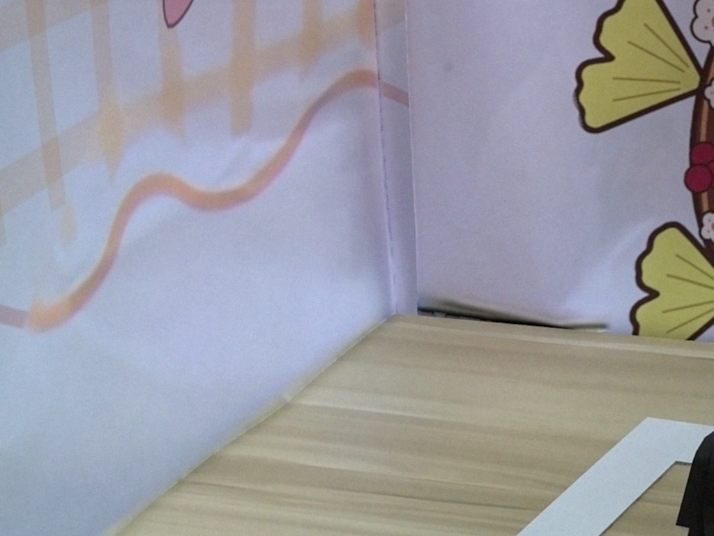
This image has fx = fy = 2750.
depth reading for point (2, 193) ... 4 ft.
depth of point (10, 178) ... 4 ft.
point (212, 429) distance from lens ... 4 ft.
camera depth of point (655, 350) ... 5 ft.
